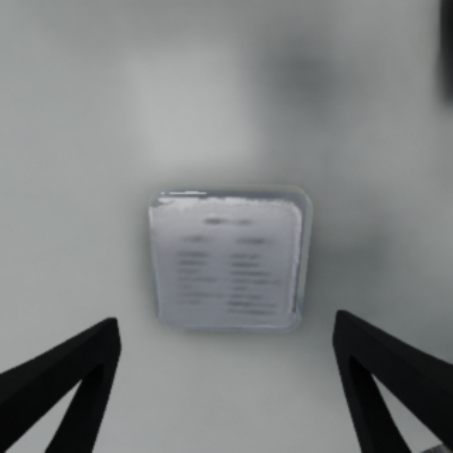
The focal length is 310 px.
Wrist image vertical direction from the tool axis for the clear case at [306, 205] ... up
the white printed card at [213, 256] side-to-side offset from the gripper axis ... left by 0.6 cm
the clear case side-to-side offset from the gripper axis ... right by 3.4 cm
